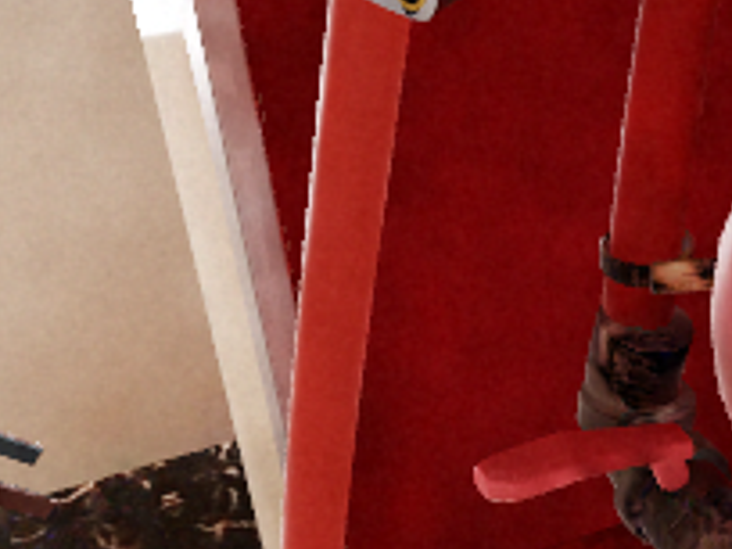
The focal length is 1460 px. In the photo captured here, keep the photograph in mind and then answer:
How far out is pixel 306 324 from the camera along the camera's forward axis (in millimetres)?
430

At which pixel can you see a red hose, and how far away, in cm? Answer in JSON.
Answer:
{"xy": [357, 177], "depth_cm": 39.8}

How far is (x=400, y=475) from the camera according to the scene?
0.549 meters

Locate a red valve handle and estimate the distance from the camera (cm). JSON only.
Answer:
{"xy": [547, 468], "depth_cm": 40.7}

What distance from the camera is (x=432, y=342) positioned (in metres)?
0.526

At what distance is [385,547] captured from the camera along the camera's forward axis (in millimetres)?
563

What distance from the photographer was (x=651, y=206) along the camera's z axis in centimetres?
42.9

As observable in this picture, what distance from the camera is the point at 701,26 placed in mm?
414

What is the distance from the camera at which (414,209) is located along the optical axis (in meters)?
0.499

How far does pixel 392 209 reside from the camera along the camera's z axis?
0.497 metres
